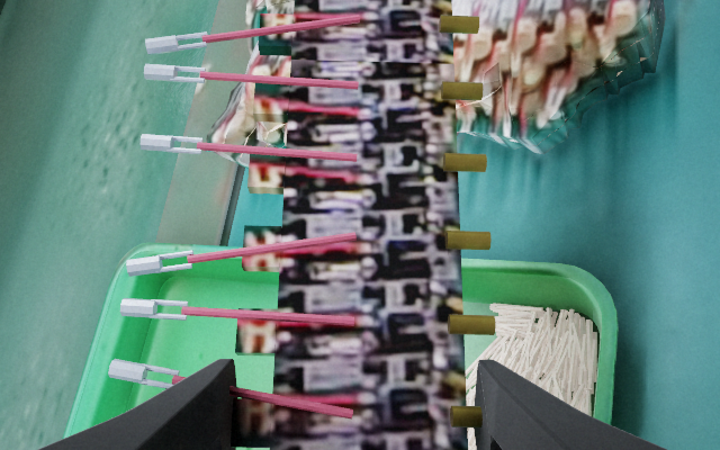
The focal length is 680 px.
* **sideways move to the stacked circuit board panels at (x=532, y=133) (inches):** 2.3 to the right
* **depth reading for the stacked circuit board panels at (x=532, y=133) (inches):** 8.9
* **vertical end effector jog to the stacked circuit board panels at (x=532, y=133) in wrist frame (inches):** 0.6 up
